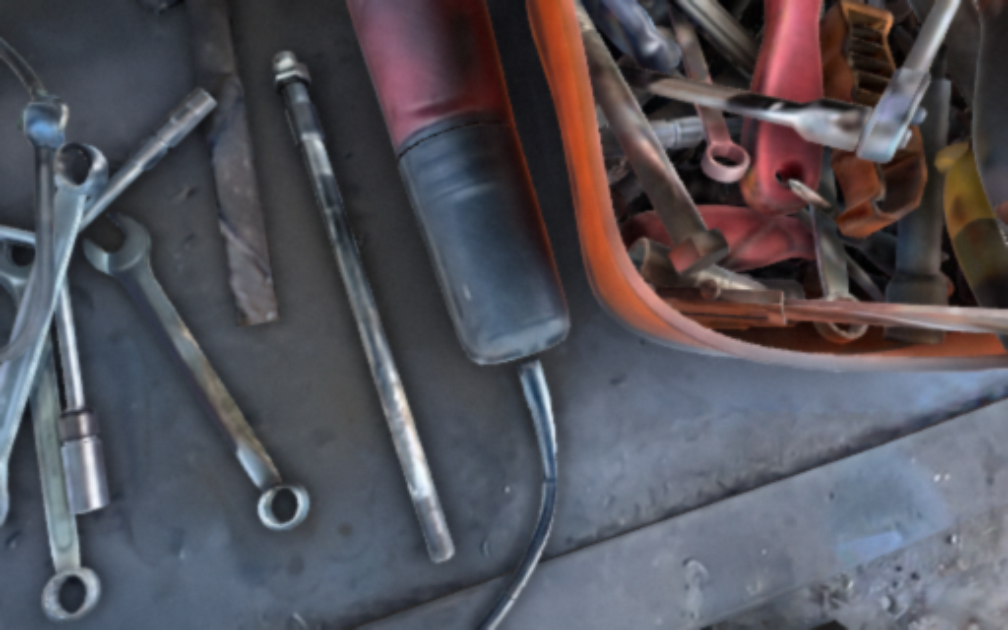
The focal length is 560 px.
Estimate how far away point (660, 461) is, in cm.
30.1
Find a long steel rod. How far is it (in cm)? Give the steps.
Pixel: (292, 87)
Opposite edges: (282, 51), (438, 562)
Apparent size = sqrt((438 - 282)^2 + (562 - 51)^2) = 534 px
Real size ≈ 27.8 cm
Distance from the camera = focal length * real size / apparent size = 560 * 27.8 / 534 = 29.2 cm
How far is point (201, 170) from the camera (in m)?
0.309
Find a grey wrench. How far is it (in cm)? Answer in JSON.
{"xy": [260, 469], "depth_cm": 28.8}
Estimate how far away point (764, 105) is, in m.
0.243
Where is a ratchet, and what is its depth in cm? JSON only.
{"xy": [867, 126], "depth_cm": 22.1}
